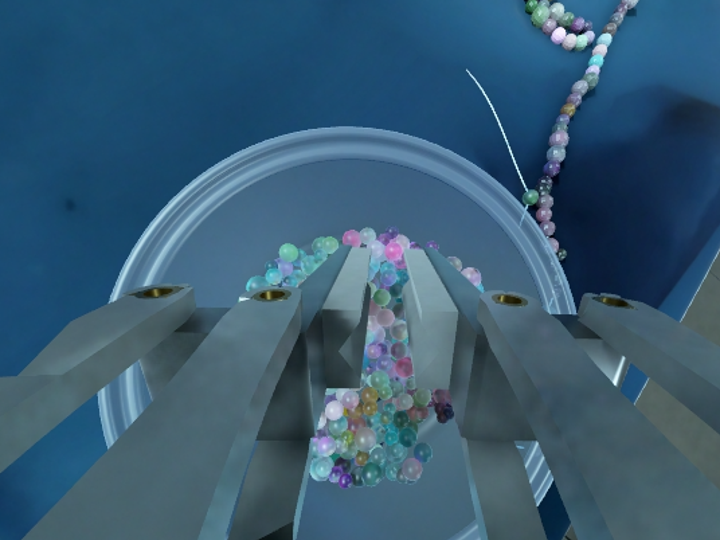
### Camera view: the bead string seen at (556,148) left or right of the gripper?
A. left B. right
B

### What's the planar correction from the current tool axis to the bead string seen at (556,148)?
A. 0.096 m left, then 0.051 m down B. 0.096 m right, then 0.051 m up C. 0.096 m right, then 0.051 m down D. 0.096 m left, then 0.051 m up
B

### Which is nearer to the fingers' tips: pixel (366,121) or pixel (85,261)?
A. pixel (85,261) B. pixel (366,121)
B

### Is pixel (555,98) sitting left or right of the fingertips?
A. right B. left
A

